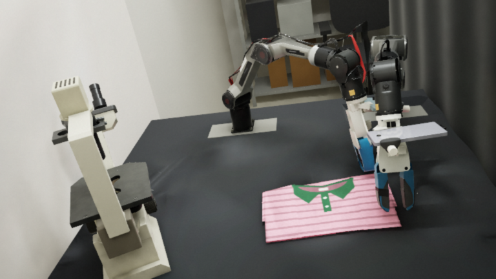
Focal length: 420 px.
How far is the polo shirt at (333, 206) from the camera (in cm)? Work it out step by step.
Physical size ≈ 32.4 cm
Opposite edges: (262, 215), (394, 199)
Size in the image = √((394 - 262)² + (215 - 199)²) = 133 px
Distance from the camera = focal length × physical size / size in the image = 420 × 32.4 / 133 = 102.3 cm
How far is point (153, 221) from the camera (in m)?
1.090
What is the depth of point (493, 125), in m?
0.980
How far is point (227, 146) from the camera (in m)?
1.430
